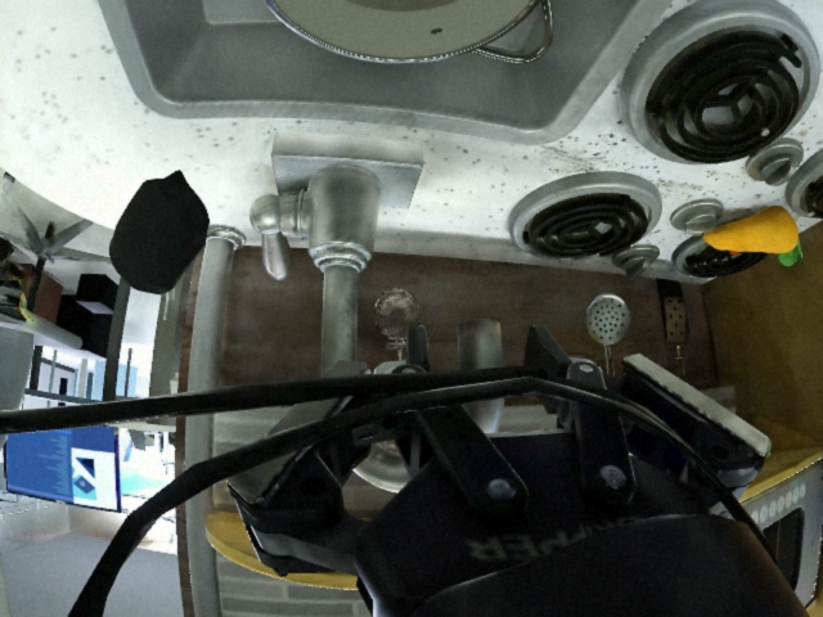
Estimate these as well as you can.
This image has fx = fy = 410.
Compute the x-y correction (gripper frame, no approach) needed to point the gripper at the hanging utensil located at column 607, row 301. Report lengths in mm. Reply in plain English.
The gripper should go 154 mm to the right and 41 mm down.
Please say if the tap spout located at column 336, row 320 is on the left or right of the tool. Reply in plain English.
Left.
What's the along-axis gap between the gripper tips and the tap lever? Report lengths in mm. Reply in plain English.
Roughly 71 mm.
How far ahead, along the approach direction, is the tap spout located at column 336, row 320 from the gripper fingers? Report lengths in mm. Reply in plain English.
40 mm ahead.
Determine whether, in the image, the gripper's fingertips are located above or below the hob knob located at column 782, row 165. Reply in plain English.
The gripper's fingertips appear below the hob knob located at column 782, row 165 in the image.
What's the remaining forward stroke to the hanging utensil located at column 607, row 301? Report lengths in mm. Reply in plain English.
Approximately 159 mm.
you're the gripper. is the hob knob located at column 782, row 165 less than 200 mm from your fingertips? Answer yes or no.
No
